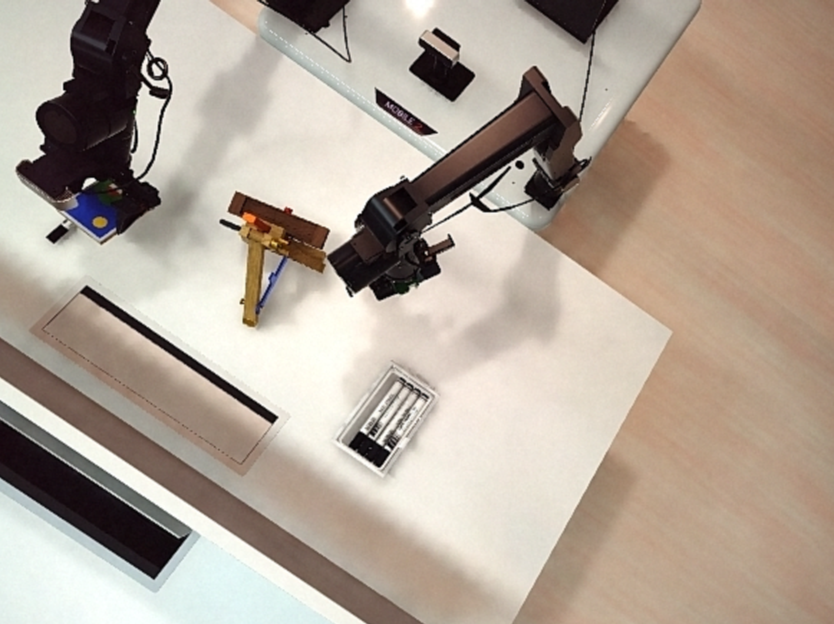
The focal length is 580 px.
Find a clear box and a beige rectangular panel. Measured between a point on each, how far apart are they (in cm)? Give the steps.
Clear box: pixel (339, 438), depth ≈ 92.4 cm
Beige rectangular panel: pixel (155, 376), depth ≈ 91.2 cm
Difference in the image plane ≈ 30.4 cm
Depth difference = 92.4 - 91.2 = 1.2 cm
Total distance = √(difference in the image plane² + depth difference²) = √(30.4² + 1.2²) = 30.4 cm
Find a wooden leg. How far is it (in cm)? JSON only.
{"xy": [247, 319], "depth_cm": 94.2}
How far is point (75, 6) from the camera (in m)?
1.030
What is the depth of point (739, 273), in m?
2.107
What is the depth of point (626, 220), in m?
2.057
